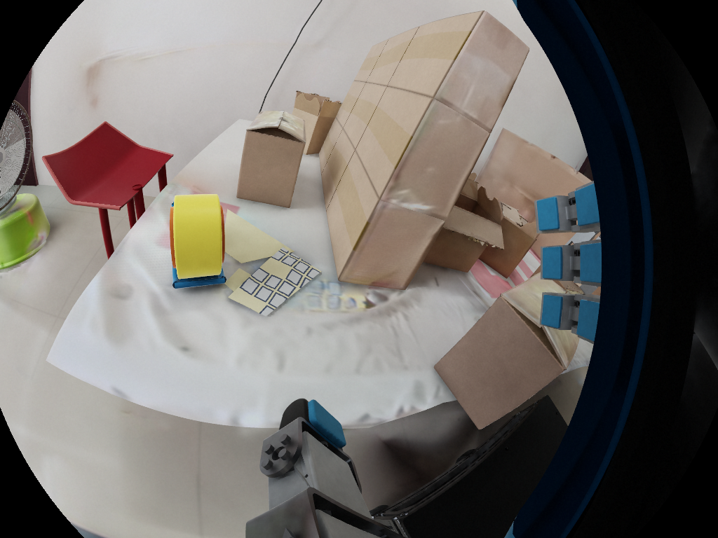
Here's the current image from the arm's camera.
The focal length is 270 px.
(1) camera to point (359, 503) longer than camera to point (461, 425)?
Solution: no
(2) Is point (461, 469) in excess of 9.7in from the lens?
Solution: yes
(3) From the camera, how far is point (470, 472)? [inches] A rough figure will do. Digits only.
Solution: 12
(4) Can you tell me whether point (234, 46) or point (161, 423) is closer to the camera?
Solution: point (161, 423)
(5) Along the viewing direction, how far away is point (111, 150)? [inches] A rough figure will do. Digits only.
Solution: 20
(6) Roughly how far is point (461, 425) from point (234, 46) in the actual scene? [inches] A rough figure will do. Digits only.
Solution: 67
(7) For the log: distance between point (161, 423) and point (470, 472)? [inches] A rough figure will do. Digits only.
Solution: 28
